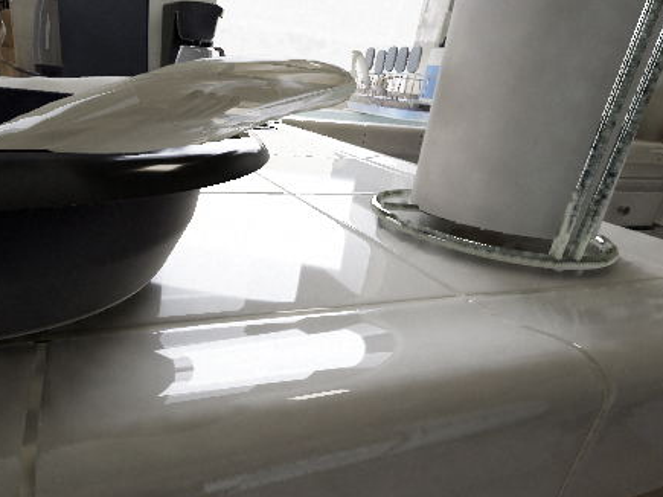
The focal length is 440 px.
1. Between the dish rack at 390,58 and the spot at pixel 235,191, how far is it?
48.5 inches
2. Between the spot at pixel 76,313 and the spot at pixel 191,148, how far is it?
2.2 inches
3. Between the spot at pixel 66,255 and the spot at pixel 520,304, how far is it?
6.6 inches
